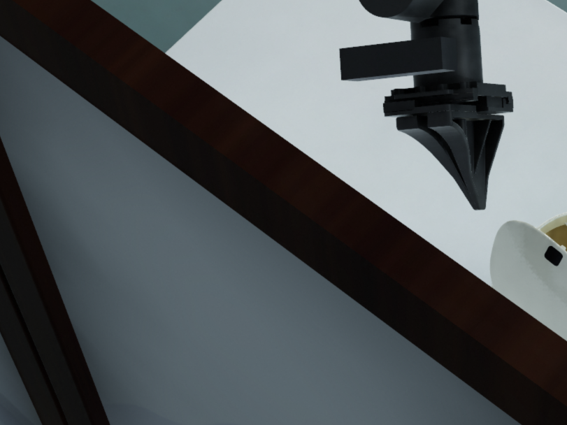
* **further back: pixel (x=170, y=186) or pixel (x=273, y=94):** pixel (x=273, y=94)
* **further back: pixel (x=300, y=124) or pixel (x=347, y=380):** pixel (x=300, y=124)
* **measured depth of pixel (x=298, y=34) (feet):** 6.2
* **pixel (x=258, y=7) z distance from camera (feet):** 6.3
* **camera range to pixel (x=550, y=89) (feet):** 6.0
* **Euclidean pixel (x=300, y=124)–pixel (x=298, y=34) (feet):** 0.4
